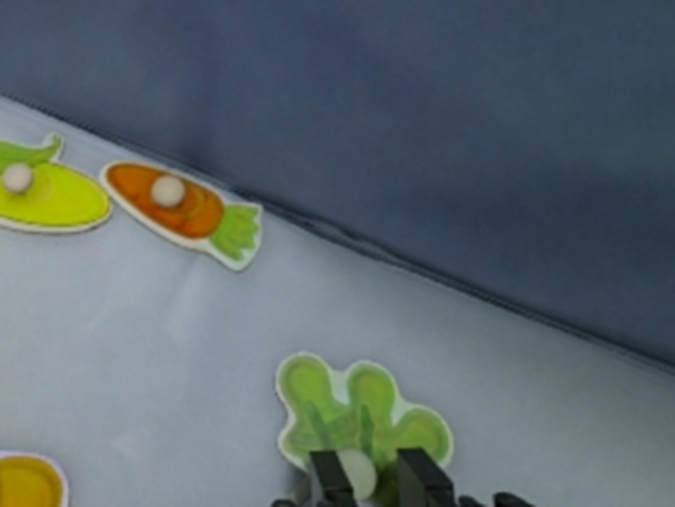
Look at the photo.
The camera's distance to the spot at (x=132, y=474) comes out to 204 mm.
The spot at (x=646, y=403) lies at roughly 248 mm from the camera.
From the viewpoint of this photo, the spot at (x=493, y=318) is 251 mm away.
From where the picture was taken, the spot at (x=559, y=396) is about 243 mm away.
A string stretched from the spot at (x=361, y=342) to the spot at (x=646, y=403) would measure 90 mm.
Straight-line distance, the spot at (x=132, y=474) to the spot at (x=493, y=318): 136 mm.
